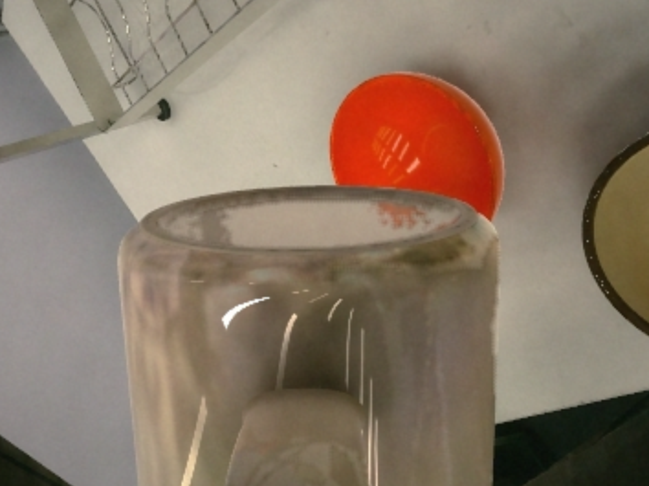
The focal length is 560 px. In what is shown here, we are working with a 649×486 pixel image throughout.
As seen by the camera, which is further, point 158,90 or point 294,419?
point 158,90

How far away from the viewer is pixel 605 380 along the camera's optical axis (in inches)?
14.23

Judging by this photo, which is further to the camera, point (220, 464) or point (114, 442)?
point (114, 442)

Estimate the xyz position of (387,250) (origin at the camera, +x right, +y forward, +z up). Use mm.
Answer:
(11, 97, -1)

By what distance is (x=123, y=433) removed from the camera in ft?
2.248

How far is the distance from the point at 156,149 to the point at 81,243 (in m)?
0.220

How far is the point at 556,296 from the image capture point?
35.8cm

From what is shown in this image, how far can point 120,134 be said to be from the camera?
2.152 feet

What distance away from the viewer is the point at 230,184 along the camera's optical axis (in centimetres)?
54.8

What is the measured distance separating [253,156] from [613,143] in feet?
0.993

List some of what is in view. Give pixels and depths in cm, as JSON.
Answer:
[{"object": "silver dish rack", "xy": [107, 116], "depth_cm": 51.6}]

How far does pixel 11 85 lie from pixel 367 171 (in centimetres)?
65.5

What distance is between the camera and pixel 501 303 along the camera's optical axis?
0.390m

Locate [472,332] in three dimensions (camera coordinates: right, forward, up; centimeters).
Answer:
(2.8, 10.7, -1.7)

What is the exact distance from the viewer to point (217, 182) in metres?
0.561

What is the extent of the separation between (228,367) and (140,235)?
0.036 meters

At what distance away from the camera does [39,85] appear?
2.657 feet

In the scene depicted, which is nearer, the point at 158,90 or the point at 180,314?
the point at 180,314
